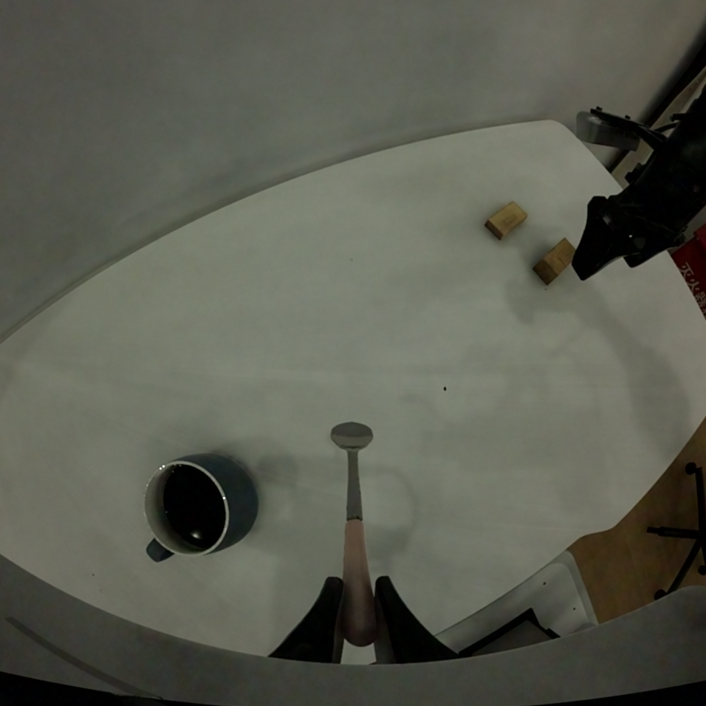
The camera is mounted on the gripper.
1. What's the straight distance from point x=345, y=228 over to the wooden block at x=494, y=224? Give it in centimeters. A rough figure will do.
19 centimeters.
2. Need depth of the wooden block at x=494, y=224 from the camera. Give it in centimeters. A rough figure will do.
40 centimeters.
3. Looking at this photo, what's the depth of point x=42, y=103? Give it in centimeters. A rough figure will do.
17 centimeters.
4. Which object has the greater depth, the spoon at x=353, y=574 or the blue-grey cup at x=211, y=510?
The blue-grey cup.
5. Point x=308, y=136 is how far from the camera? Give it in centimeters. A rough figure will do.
39 centimeters.
